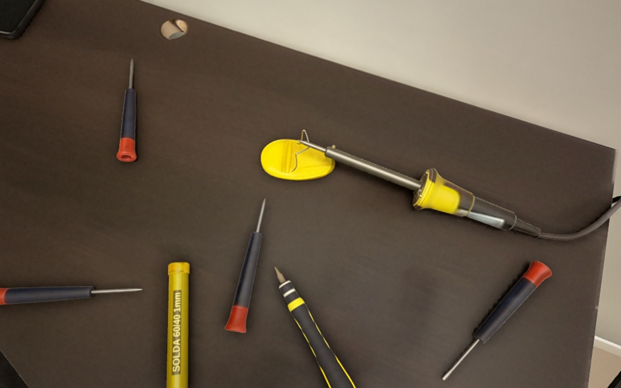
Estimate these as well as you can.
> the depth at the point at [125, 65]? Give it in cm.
I'd estimate 37.7 cm.
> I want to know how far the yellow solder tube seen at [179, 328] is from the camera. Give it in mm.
269 mm or so.
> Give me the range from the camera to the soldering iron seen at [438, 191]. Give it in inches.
11.4 in or so.
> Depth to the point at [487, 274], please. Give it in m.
The camera is 0.298 m from the point at [487, 274].
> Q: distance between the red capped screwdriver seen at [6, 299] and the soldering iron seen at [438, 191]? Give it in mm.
They're about 347 mm apart.
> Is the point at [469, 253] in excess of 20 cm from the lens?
Yes.
